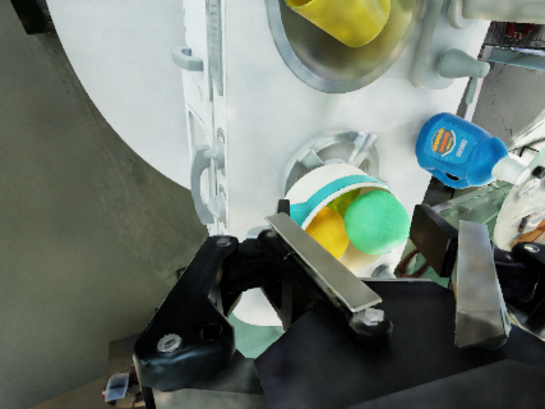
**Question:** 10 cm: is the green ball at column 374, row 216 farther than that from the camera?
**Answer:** yep

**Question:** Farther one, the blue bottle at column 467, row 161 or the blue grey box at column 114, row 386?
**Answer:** It's the blue grey box.

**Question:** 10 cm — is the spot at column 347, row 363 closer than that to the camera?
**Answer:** yep

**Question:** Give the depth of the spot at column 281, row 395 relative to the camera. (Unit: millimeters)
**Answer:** Close to 64 mm.

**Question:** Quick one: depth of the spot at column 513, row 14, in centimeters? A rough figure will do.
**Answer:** About 24 cm from the camera.

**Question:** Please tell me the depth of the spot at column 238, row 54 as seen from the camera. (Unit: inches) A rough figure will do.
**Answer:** Somewhere near 10 in.

